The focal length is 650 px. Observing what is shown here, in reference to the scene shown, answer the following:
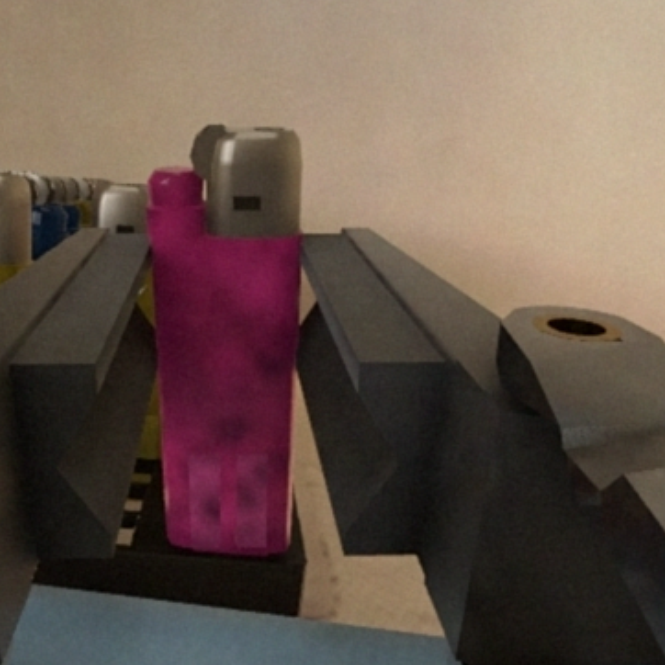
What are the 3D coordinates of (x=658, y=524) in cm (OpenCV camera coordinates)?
(1.3, 0.8, 2.8)

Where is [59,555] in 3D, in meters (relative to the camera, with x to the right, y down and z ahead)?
(-0.027, 0.022, 0.060)

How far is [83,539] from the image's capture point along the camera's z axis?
0.06 metres

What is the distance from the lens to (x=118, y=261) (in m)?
0.09

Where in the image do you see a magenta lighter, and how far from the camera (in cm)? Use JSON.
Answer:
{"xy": [243, 291], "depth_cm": 10.1}

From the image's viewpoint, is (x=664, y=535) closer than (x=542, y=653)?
Yes

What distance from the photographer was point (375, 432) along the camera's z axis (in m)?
0.07

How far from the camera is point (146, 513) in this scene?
5.04 inches

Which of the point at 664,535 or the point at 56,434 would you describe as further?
the point at 56,434

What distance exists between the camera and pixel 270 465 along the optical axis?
0.11 metres

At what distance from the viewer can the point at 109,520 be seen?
0.06m

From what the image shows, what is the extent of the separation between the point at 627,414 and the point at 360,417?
37mm

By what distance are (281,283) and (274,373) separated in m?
0.01

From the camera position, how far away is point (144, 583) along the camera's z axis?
11.5 centimetres

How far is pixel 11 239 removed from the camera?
0.10 meters

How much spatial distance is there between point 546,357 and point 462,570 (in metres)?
0.02
